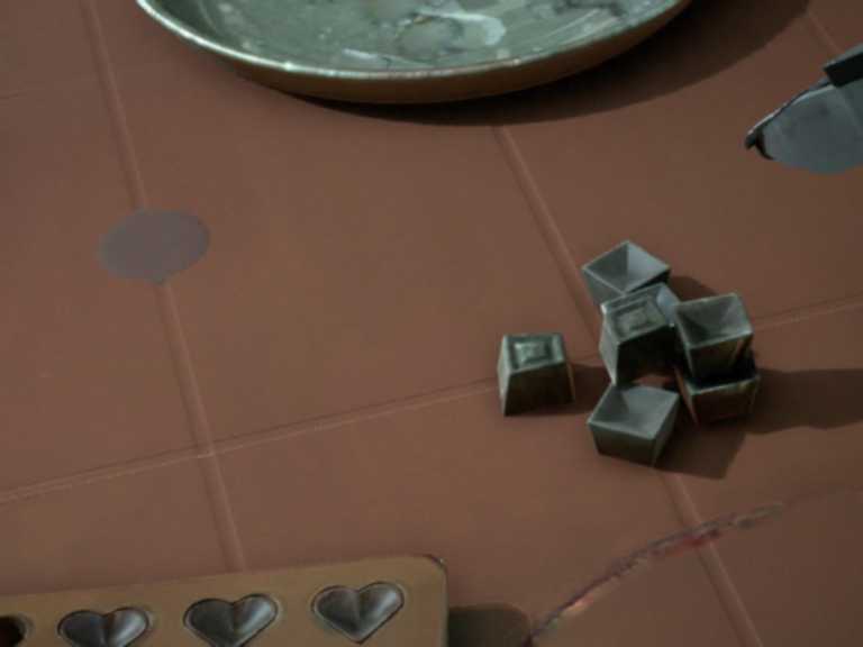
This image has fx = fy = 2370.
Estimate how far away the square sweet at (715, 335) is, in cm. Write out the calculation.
Real size ≈ 2.7 cm
Endpoints: (706, 297), (724, 372)
Size in pixels = sqrt((724 - 706)^2 + (372 - 297)^2) = 77 px
Depth = focal length * real size / size in pixels = 2370 * 2.7 / 77 = 83.1 cm
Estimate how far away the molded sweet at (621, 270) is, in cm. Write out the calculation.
Real size ≈ 2.7 cm
Endpoints: (586, 282), (657, 259)
Size in pixels = sqrt((657 - 586)^2 + (282 - 259)^2) = 75 px
Depth = focal length * real size / size in pixels = 2370 * 2.7 / 75 = 85.3 cm
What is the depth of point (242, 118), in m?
0.99
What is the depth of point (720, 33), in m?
1.01
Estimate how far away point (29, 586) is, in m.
0.78
